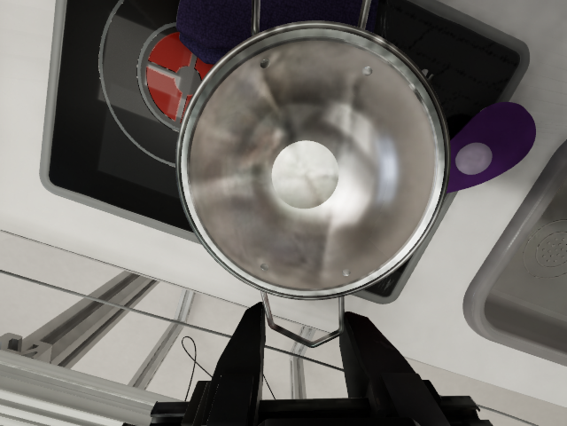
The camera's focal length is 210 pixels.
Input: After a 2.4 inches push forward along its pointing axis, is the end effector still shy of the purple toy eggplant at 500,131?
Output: No.
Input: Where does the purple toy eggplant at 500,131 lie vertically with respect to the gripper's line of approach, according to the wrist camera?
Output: It's 3.6 inches up.
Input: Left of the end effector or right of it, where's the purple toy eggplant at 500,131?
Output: My answer: right.
